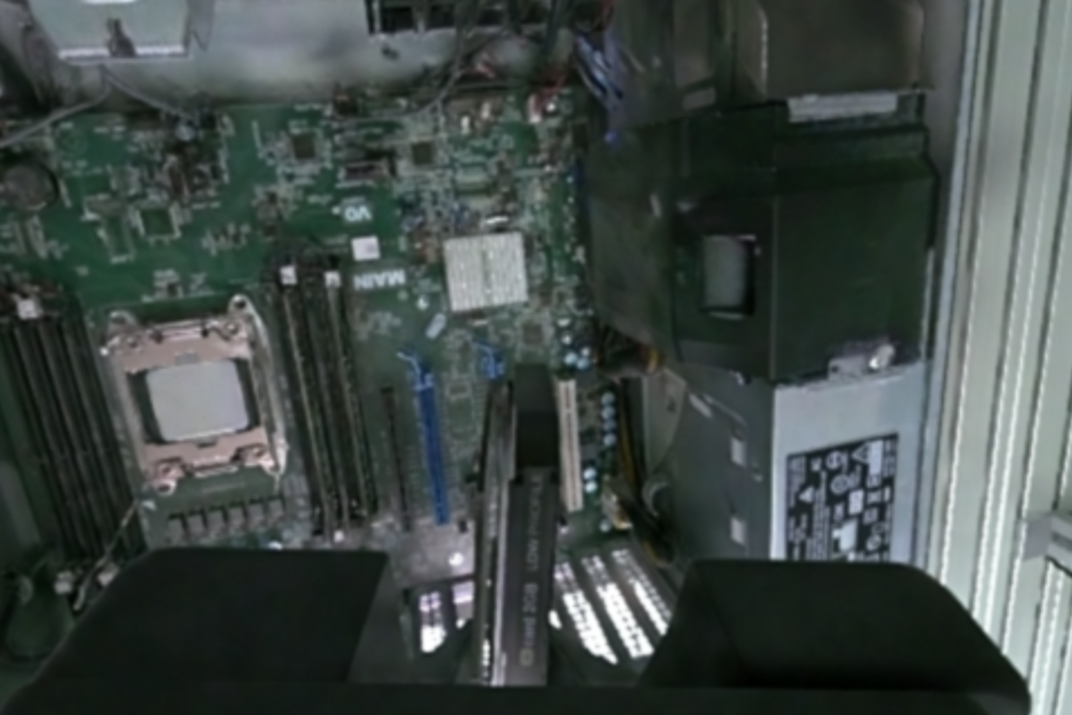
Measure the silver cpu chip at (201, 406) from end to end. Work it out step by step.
Actual size: about 4.9 cm
Edge pixels: (188, 353), (211, 442)
Size in pixels = sqrt((211 - 188)^2 + (442 - 353)^2) = 92 px
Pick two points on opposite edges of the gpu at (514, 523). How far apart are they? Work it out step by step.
Actual size: about 1.5 cm
Edge pixels: (474, 523), (556, 523)
Size in pixels = 556 - 474 = 82 px
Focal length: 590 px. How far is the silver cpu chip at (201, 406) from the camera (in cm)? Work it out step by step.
Distance = focal length * actual size / size in pixels = 590 * 4.9 / 92 = 31.4 cm
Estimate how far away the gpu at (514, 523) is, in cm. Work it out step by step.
Distance = focal length * actual size / size in pixels = 590 * 1.5 / 82 = 10.8 cm
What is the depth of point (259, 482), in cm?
32.8
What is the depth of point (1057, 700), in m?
0.585
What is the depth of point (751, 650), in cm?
3.8
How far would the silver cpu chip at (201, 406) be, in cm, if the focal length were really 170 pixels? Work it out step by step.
Distance = focal length * actual size / size in pixels = 170 * 4.9 / 92 = 9.1 cm
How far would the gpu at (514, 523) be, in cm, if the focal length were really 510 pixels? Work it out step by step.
Distance = focal length * actual size / size in pixels = 510 * 1.5 / 82 = 9.3 cm
